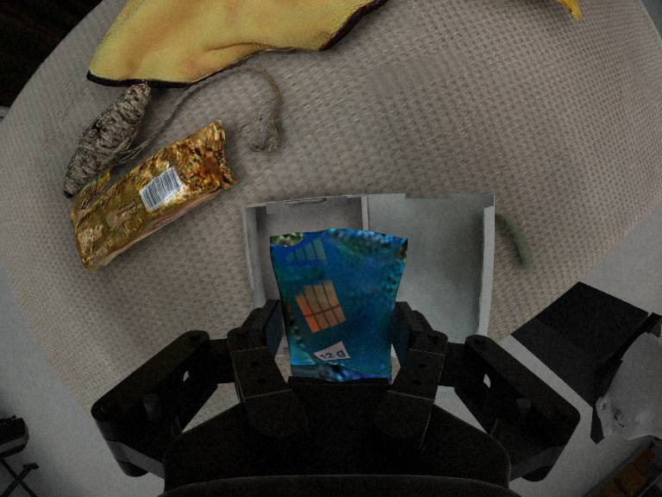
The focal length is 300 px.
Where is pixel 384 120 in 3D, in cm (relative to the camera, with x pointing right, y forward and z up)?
(4.6, 24.3, 11.2)

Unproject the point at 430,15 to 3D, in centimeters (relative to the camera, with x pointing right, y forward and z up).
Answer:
(9.8, 22.1, 22.9)

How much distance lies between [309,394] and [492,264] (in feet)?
0.45

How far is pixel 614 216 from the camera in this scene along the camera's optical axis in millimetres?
258

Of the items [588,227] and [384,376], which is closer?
[384,376]

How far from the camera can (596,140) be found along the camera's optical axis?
0.795 ft

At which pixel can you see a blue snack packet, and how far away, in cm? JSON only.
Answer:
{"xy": [346, 304], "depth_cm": 13.5}

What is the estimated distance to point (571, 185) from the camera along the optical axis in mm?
253

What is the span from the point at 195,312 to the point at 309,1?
30.9cm

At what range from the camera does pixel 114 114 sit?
19.7 centimetres

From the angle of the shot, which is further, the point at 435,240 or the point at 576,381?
the point at 576,381

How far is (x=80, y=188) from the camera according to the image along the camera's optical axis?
22.5 cm

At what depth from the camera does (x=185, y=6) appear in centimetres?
17.8

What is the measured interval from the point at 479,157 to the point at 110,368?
1.596ft

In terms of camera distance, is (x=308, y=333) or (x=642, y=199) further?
(x=642, y=199)

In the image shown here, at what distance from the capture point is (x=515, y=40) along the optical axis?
0.731ft

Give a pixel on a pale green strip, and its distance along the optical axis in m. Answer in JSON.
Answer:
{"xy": [525, 261], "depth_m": 0.259}

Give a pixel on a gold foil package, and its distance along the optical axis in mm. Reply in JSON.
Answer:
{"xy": [153, 201], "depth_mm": 205}

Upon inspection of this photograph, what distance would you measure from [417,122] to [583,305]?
1.632 ft

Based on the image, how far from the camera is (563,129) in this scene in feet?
0.79
